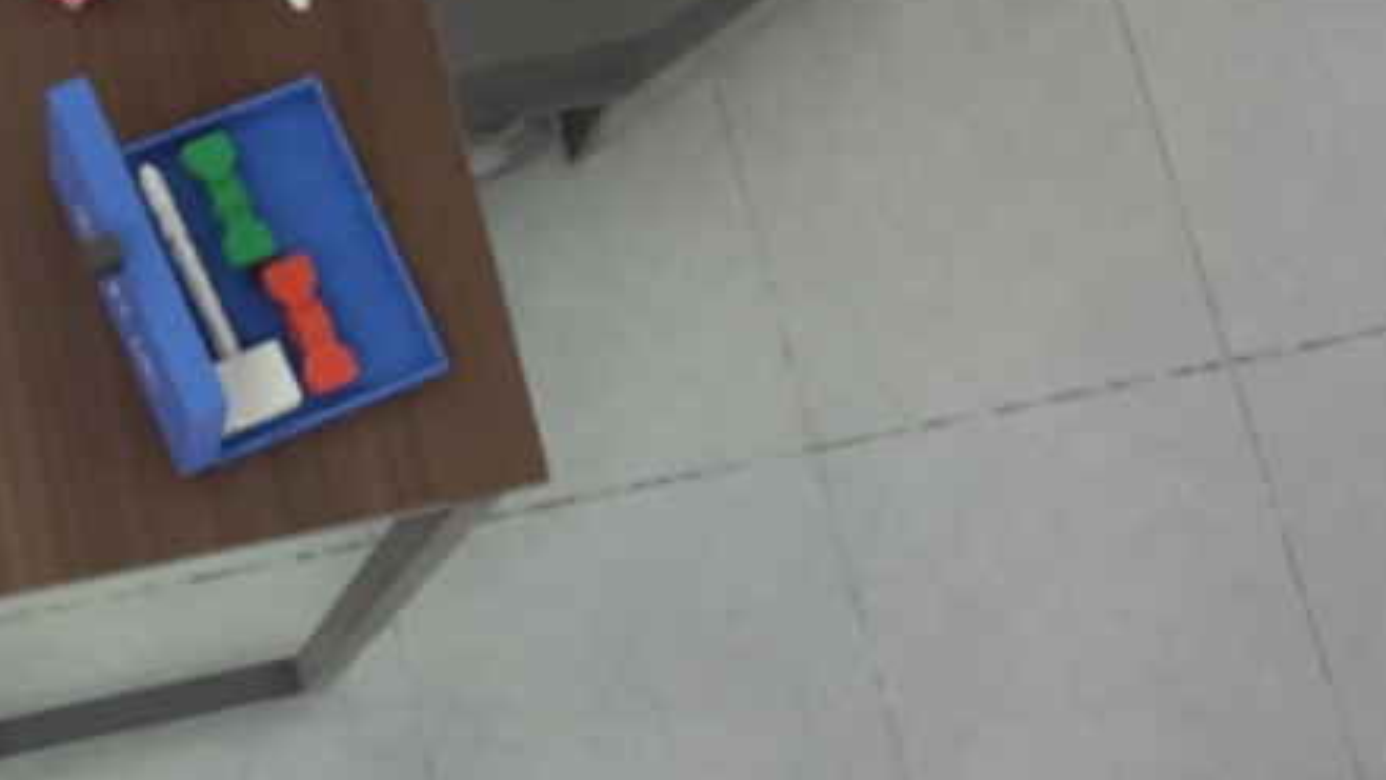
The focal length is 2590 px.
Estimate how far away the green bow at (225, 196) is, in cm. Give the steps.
Real size ≈ 7.0 cm
Endpoints: (200, 138), (256, 265)
Size in pixels = √((256 - 200)² + (265 - 138)²) = 139 px
Distance = focal length × real size / size in pixels = 2590 × 7.0 / 139 = 130.4 cm
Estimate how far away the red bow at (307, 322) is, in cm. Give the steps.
Real size ≈ 6.9 cm
Endpoints: (281, 262), (337, 388)
Size in pixels = √((337 - 281)² + (388 - 262)²) = 138 px
Distance = focal length × real size / size in pixels = 2590 × 6.9 / 138 = 129.5 cm
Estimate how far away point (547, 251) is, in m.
2.28
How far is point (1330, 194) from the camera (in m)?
2.38
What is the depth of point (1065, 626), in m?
2.25
